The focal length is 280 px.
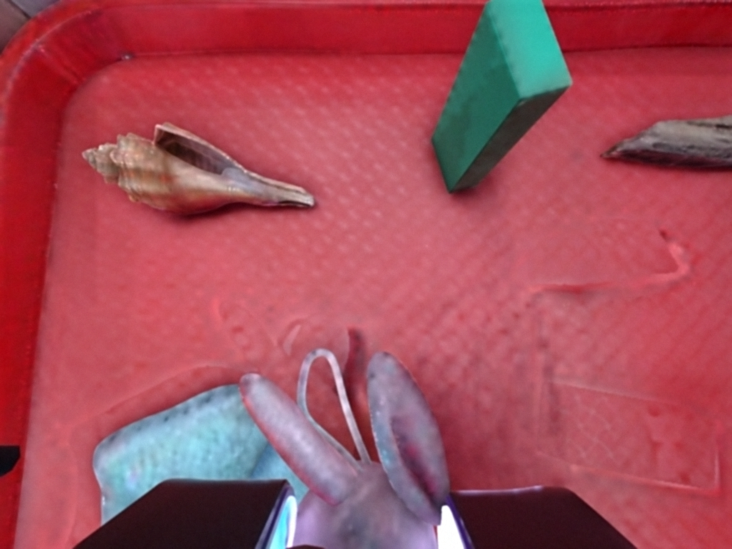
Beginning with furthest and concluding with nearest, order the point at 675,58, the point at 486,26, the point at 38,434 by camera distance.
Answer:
the point at 675,58
the point at 38,434
the point at 486,26

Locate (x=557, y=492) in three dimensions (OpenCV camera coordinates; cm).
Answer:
(4.1, 4.7, 6.0)

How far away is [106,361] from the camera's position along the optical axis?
123 mm

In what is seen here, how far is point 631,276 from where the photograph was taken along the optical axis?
128mm

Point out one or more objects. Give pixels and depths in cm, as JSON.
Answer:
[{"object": "green block", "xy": [476, 114], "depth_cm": 9.1}, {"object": "pink plush bunny", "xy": [397, 513], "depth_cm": 6.1}, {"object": "shell", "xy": [183, 167], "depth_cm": 11.2}]

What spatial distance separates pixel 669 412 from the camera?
122 mm

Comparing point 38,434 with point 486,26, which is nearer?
point 486,26

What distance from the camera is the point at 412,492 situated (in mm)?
61

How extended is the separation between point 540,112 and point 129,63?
0.605ft

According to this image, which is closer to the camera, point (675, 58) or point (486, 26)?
point (486, 26)

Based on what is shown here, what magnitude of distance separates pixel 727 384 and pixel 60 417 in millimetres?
289

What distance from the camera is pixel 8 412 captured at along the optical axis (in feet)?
0.378

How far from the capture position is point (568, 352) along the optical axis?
4.89 inches

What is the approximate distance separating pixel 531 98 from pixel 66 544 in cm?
23.0

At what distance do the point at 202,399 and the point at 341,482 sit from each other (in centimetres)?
7.8

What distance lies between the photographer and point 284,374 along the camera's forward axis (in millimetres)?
122

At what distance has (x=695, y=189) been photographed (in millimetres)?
133

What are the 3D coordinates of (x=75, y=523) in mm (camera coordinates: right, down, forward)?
(-119, 102, 116)
